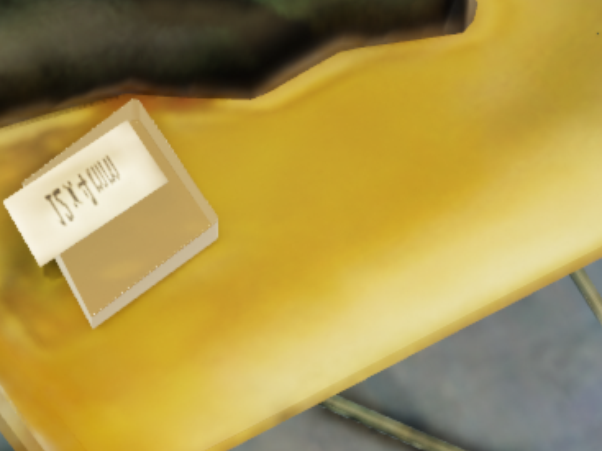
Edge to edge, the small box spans 0.3 ft.
